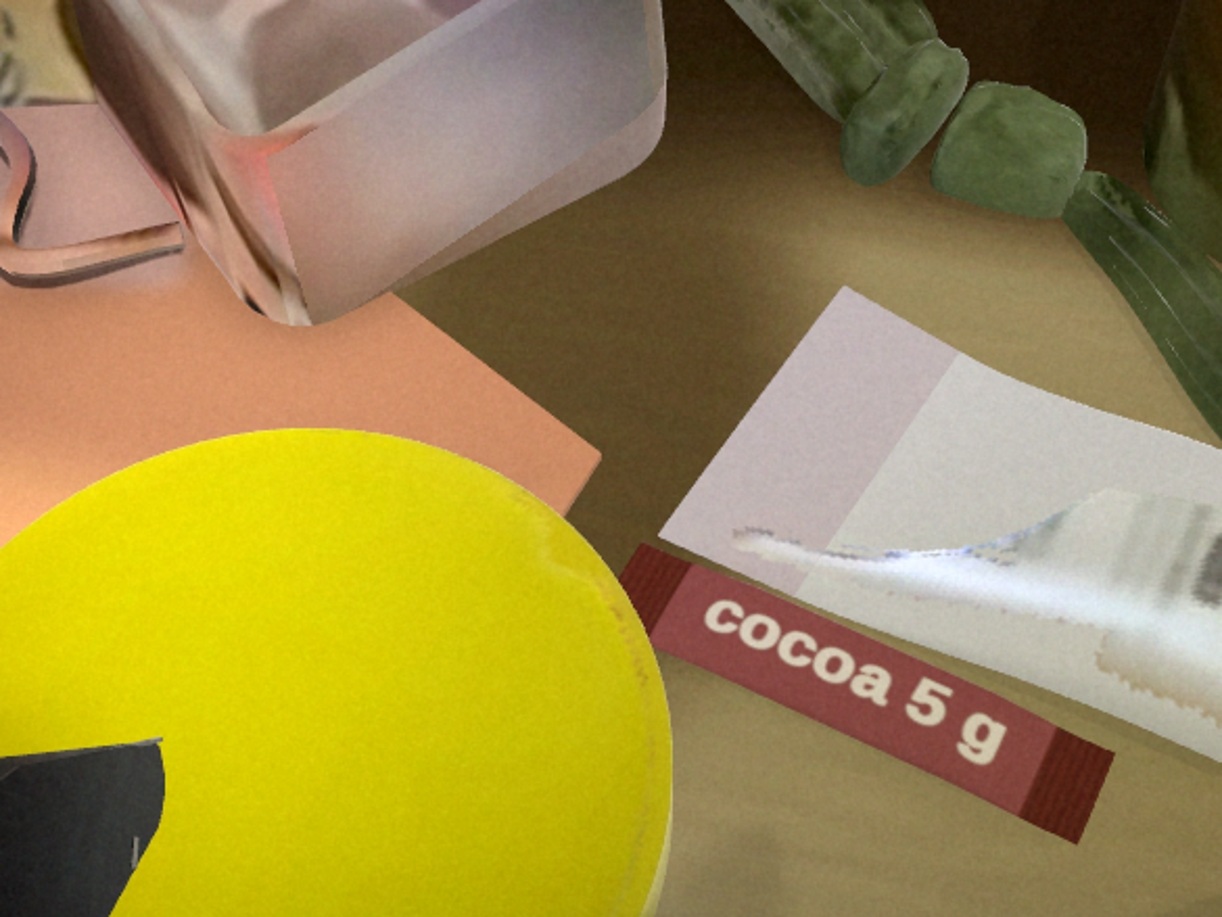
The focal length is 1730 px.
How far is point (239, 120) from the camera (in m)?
0.318
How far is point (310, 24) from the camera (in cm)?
32.2
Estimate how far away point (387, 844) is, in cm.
19.5
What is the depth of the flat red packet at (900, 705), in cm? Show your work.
Actual size ≈ 8.6 cm
Endpoints: (620, 574), (1097, 797)
Size in the image = √((1097 - 620)² + (797 - 574)²) = 527 px
Depth = focal length × actual size / size in the image = 1730 × 8.6 / 527 = 28.2 cm
